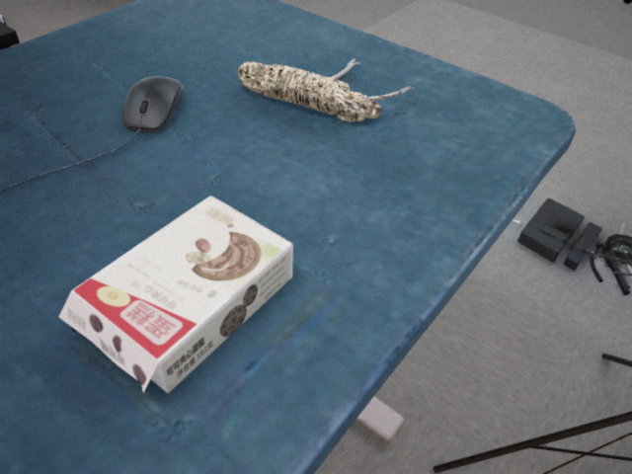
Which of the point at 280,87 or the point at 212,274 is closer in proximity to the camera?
the point at 212,274

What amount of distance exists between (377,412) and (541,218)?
2.682 feet

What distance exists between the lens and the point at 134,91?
672 millimetres

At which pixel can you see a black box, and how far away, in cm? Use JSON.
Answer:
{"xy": [554, 222], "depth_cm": 162.8}

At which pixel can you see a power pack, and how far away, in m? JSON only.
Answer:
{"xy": [588, 235], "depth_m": 1.612}

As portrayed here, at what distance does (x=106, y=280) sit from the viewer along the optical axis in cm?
44.0

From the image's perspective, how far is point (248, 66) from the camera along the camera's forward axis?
69.8 centimetres

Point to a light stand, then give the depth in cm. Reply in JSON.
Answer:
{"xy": [444, 467], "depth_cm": 111.7}

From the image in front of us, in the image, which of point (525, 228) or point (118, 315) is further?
point (525, 228)

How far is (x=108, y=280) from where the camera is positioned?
44.0 centimetres

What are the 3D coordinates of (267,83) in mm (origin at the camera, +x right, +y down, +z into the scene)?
(-62, -193, 698)

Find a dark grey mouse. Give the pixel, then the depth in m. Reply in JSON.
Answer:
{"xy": [146, 106], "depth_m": 0.658}

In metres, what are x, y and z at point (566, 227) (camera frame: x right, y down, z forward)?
(0.730, -0.027, 1.615)

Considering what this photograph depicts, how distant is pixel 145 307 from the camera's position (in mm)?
423

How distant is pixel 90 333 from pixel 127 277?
1.98 inches

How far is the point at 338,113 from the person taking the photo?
0.685 m

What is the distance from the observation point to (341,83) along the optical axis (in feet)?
2.233

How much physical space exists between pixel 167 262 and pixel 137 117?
0.272 m

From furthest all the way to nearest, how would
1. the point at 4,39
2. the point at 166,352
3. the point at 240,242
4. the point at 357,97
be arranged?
the point at 4,39 > the point at 357,97 > the point at 240,242 > the point at 166,352

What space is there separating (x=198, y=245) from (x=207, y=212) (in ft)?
0.135

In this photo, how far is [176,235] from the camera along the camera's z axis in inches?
18.84
